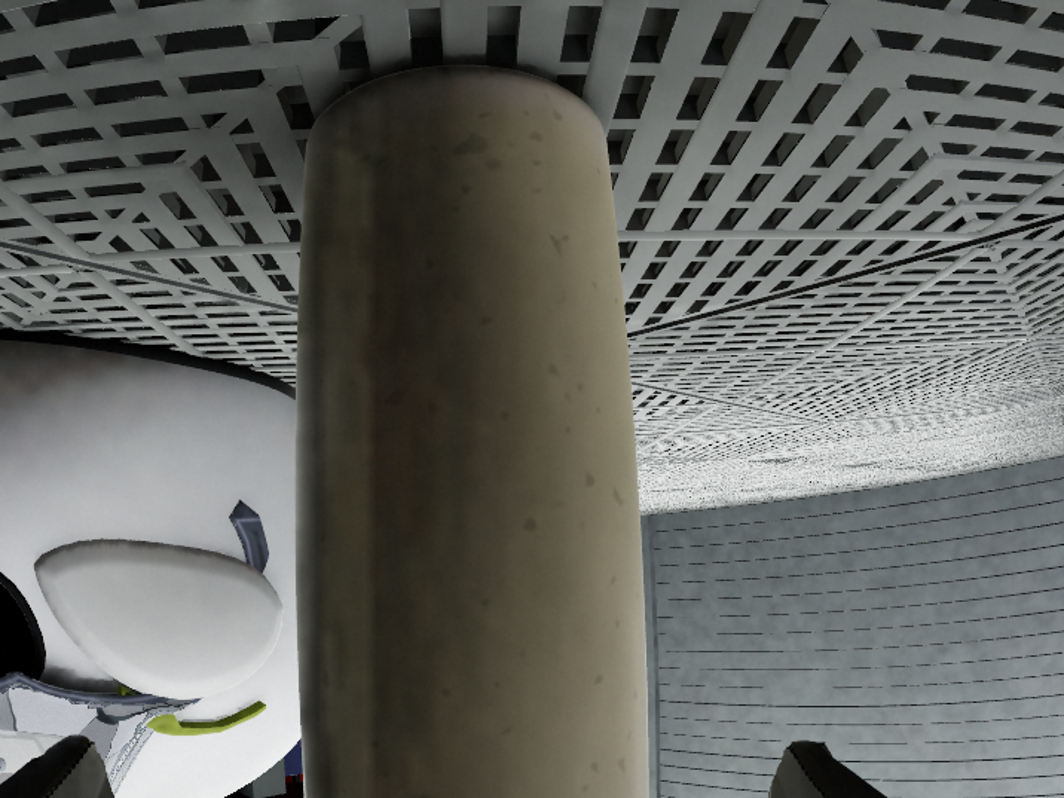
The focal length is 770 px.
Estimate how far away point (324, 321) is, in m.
0.123
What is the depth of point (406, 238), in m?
0.118
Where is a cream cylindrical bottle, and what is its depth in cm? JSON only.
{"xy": [491, 647], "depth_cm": 10.1}
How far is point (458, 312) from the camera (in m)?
0.114
